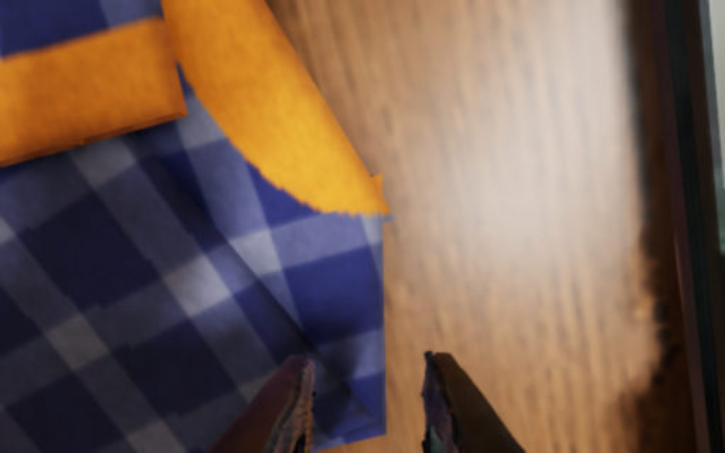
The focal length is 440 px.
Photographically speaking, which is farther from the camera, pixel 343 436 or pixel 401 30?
pixel 343 436

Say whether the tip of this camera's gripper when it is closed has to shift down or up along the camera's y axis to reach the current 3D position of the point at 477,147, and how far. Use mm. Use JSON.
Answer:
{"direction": "up", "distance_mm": 54}

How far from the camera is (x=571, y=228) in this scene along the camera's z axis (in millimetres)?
128

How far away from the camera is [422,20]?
0.377 ft

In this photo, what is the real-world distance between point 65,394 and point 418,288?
0.109 metres

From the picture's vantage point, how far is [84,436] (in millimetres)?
134

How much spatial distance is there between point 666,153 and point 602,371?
68 millimetres

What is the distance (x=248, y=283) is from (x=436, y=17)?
0.286ft

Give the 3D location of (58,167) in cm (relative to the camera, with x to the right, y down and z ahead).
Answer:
(-7.9, -1.5, 11.5)

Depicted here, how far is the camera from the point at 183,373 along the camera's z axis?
5.08 inches

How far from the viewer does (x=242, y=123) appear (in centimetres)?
11.7

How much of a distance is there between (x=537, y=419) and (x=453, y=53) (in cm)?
11.6

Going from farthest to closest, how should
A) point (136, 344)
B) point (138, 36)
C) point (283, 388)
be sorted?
point (136, 344)
point (138, 36)
point (283, 388)

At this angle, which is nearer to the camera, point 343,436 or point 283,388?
point 283,388

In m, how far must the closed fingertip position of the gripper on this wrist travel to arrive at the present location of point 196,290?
0.056

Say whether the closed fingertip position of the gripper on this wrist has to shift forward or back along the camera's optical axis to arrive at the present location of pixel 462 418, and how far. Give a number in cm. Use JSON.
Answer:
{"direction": "back", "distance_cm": 3.1}

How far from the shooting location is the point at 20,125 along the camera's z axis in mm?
107

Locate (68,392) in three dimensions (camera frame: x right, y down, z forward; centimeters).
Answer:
(-8.7, 4.9, 13.1)

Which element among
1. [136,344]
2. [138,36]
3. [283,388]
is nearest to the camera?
[283,388]

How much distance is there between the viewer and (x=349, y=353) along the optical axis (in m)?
0.132

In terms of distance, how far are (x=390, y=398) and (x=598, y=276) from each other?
74 millimetres

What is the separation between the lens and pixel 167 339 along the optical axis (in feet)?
0.415

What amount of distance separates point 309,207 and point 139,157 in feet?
0.150

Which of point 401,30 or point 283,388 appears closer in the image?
point 283,388

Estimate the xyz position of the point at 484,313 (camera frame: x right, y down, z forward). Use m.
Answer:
(0.037, 0.026, 0.134)

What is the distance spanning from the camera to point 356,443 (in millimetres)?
145

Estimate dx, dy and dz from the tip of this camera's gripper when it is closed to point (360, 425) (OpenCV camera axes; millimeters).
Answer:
(-1, 28, 39)
